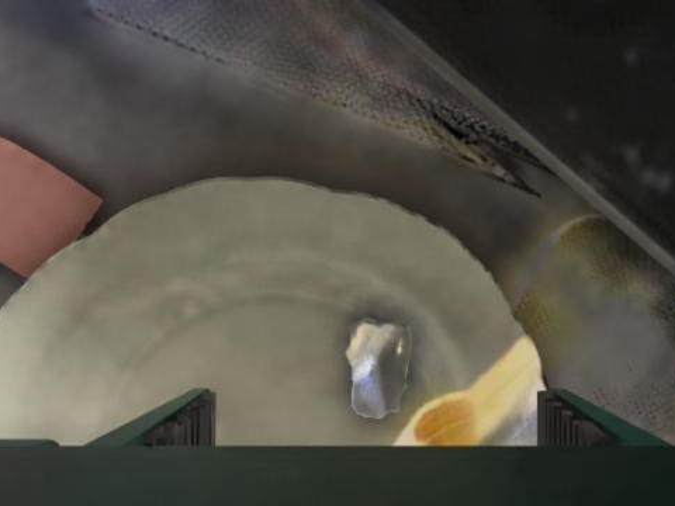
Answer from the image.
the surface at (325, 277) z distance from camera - 26.0 centimeters.
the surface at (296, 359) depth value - 27.4 centimeters.
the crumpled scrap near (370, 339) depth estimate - 26.0 centimeters.
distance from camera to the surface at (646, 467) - 6.3 centimeters.
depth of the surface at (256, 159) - 26.3 centimeters.
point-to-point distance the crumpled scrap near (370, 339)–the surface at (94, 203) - 12.2 centimeters.
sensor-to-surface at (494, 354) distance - 26.6 centimeters.
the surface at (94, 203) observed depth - 25.8 centimeters.
